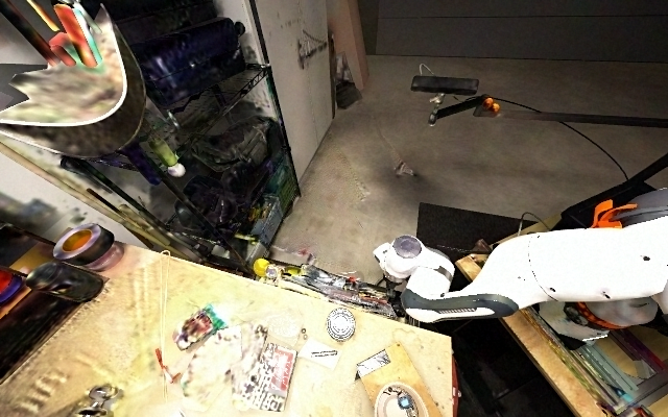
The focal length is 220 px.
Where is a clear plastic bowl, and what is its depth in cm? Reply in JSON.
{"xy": [381, 410], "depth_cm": 52.6}
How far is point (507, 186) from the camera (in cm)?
206.8
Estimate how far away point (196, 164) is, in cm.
153.1
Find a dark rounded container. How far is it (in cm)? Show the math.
Location: (51, 279)
Edges: (61, 297), (69, 266)
Apparent span = √((69 − 61)² + (297 − 266)²) = 32 px
Actual span ≈ 9.7 cm
Distance = focal length × actual span ÷ apparent span = 220 × 9.7 ÷ 32 = 66.7 cm
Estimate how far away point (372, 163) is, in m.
2.38
